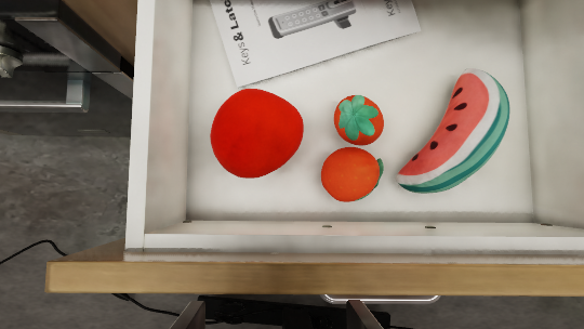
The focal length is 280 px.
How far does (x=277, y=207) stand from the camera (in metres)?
0.293

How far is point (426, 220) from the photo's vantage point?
302 millimetres

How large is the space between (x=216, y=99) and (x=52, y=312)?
1139 millimetres

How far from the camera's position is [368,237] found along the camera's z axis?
7.98 inches

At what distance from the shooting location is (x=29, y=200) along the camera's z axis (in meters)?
0.951

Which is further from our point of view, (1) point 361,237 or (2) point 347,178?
(2) point 347,178

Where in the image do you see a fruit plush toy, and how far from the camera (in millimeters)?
(359, 175), 256 millimeters

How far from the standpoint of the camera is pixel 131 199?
19.4 centimetres

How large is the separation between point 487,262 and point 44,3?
0.449 meters

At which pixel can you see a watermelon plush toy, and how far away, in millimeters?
(446, 150), 260 millimeters

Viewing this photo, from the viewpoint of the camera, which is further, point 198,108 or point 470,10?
point 470,10

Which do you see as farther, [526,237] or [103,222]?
[103,222]

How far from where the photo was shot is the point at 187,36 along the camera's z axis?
0.291 m

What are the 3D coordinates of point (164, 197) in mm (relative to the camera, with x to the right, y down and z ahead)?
(-108, 28, 230)

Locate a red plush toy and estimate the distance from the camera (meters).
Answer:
[260,146], 0.212 meters

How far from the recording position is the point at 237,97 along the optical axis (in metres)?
0.227

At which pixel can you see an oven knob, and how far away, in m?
(5,57), 0.319 m

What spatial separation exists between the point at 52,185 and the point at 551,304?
1.825 metres

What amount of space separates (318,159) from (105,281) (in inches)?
8.34

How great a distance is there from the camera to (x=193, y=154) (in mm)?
292

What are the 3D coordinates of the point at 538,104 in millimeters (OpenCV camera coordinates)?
(254, -62, 308)
